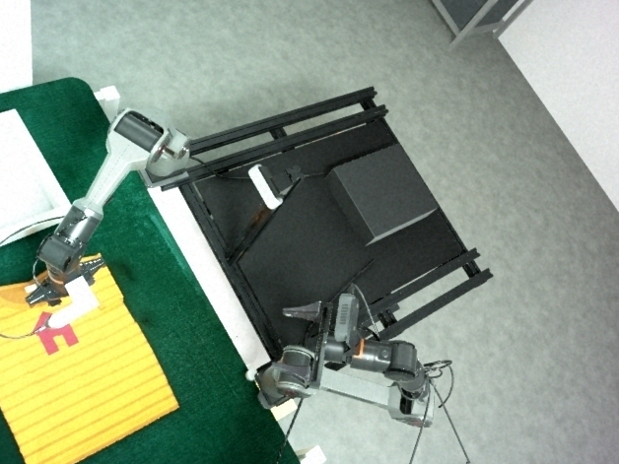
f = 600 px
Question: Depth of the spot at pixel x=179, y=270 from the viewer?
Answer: Maybe 4.9 ft.

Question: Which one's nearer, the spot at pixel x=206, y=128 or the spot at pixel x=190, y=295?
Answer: The spot at pixel x=190, y=295 sits closer.

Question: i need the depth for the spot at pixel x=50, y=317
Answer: The depth is 3.7 ft.

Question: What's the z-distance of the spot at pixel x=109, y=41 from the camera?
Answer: About 8.4 ft.

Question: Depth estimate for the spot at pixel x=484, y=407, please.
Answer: It's 8.3 ft away.

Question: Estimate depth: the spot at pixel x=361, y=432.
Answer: Approximately 7.5 ft.

